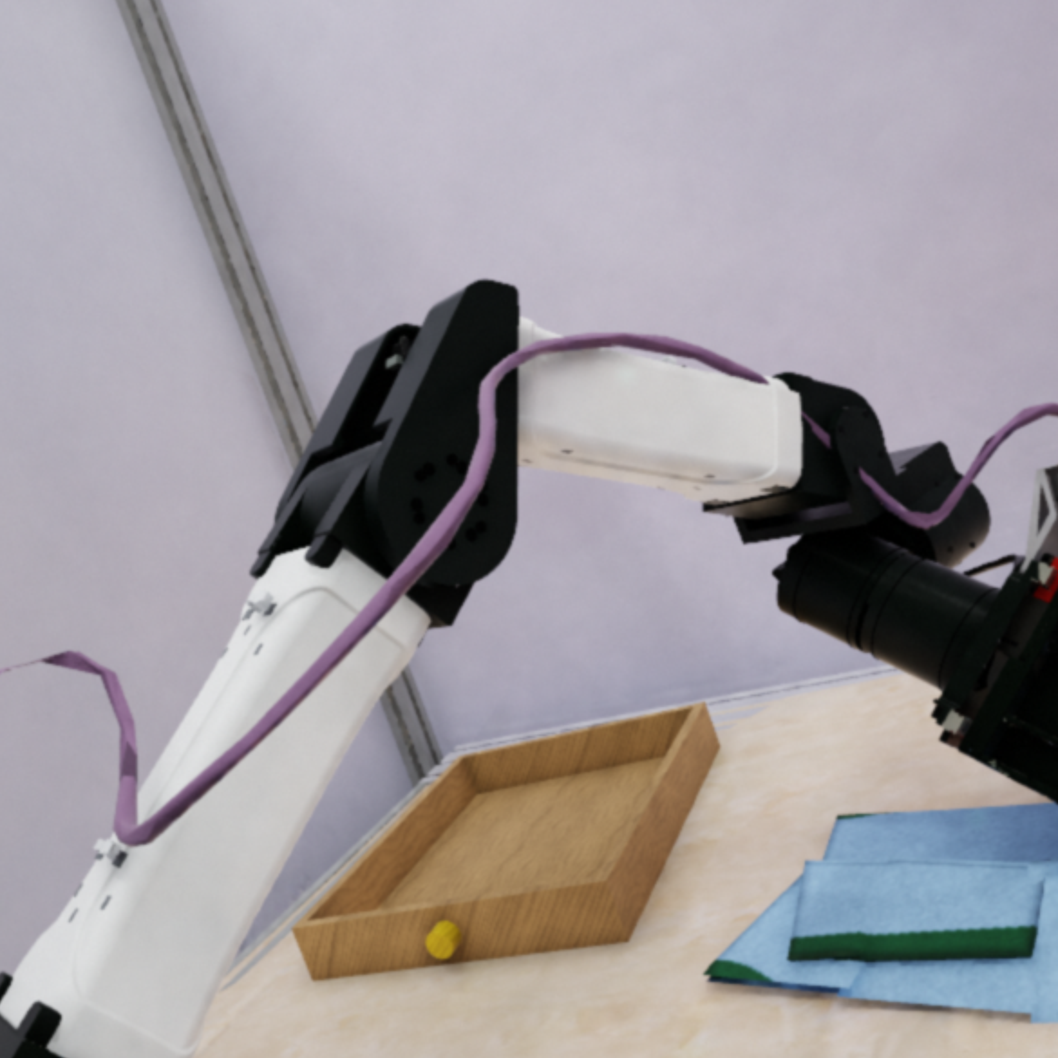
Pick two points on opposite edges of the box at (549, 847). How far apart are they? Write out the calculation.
Real size: about 25.4 cm
Endpoints: (322, 897), (686, 817)
Apparent size = sqrt((686 - 322)^2 + (897 - 817)^2) = 373 px
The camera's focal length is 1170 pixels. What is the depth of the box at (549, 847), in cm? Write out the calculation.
Depth = focal length * real size / apparent size = 1170 * 25.4 / 373 = 79.7 cm
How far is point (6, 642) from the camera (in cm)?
81.6
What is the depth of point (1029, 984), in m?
0.49
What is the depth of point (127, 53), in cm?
108.4
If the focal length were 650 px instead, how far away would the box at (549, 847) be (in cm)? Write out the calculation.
Depth = focal length * real size / apparent size = 650 * 25.4 / 373 = 44.3 cm
